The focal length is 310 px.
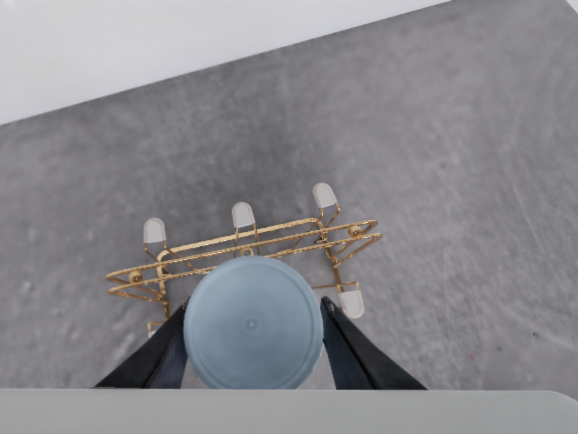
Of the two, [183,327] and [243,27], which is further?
[243,27]

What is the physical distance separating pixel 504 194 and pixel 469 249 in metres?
0.104

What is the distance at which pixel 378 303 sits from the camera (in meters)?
0.415

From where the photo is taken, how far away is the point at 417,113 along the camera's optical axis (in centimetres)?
51.1

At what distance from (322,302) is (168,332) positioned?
2.87 inches

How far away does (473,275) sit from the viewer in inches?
17.38

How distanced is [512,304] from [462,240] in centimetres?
9.7

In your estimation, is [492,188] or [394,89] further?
[394,89]

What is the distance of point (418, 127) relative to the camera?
50.3cm

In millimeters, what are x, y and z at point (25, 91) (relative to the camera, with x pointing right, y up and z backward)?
(-383, 181, -397)

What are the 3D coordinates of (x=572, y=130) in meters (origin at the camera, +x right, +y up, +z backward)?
(0.428, 0.133, -0.529)

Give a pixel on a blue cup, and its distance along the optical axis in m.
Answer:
(248,316), 0.125 m

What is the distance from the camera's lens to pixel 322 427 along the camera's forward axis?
2.2cm

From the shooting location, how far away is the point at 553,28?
23.26 inches

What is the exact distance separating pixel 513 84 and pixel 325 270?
1.444 ft

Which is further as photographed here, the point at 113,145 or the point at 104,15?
the point at 113,145

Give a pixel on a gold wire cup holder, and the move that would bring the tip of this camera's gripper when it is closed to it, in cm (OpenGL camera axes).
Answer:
(241,216), offset (-2.9, 4.6, -12.8)

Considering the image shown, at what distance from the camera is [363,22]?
0.551 m

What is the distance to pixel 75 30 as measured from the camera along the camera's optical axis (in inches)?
14.03
